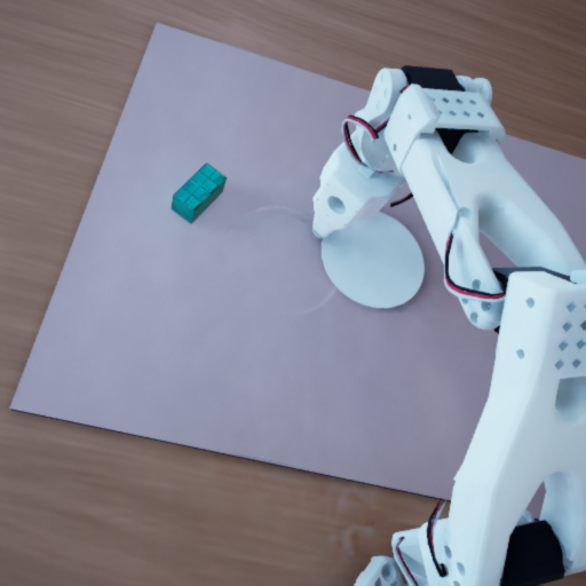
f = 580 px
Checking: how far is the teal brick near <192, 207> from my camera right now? About 420mm.
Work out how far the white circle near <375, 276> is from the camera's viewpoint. About 461mm.
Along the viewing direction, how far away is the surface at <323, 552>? About 371mm.
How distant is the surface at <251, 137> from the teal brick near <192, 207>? About 103mm.
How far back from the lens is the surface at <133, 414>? About 371mm.
